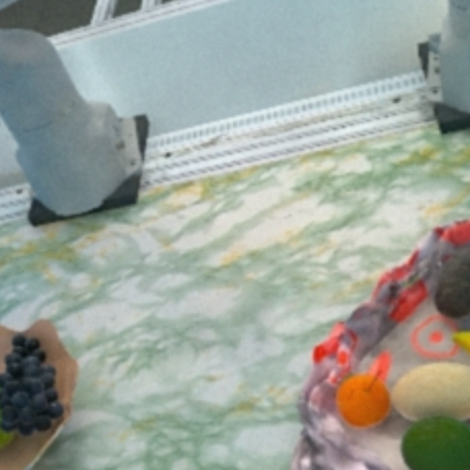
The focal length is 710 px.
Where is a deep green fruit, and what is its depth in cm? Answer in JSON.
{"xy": [440, 454], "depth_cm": 61.1}
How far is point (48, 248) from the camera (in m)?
1.043
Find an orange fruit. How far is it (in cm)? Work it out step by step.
Pixel: (361, 392)
Opposite edges: (336, 401), (389, 401)
Size in the image = 389 - 336 = 53 px
Real size: about 5.0 cm
Distance = focal length * real size / size in the image = 710 * 5.0 / 53 = 67.0 cm
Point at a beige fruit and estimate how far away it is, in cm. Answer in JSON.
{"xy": [433, 382], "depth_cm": 64.5}
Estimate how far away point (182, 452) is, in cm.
75.2
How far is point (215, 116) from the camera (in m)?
1.135
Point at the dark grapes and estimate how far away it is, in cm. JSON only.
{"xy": [21, 390], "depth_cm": 77.3}
